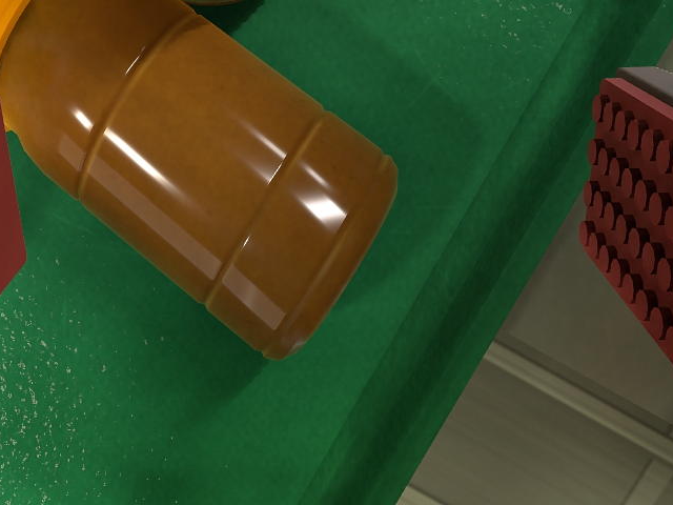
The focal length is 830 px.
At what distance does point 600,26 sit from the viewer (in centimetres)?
24.4

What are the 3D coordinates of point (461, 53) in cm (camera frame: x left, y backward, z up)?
(-3.7, -25.1, 6.0)

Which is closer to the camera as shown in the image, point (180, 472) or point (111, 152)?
point (111, 152)

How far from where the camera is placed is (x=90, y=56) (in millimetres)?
193

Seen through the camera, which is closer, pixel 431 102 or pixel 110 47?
pixel 110 47

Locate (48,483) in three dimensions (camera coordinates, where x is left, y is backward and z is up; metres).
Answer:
(0.092, -0.264, -0.074)

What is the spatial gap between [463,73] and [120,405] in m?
0.148

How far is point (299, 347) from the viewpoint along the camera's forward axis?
0.708ft

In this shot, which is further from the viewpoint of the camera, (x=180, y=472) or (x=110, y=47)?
(x=180, y=472)

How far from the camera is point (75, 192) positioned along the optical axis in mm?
212

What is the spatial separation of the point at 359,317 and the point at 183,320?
5.5 cm

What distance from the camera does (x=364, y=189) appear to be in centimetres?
20.5

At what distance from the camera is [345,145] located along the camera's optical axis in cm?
21.0

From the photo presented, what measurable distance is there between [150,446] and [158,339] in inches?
1.37

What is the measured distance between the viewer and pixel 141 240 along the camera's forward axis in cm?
20.9

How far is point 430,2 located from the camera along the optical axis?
249 millimetres

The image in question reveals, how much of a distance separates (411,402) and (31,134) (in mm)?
129

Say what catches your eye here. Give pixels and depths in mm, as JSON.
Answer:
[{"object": "yellow capped jar", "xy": [203, 159], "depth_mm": 196}]
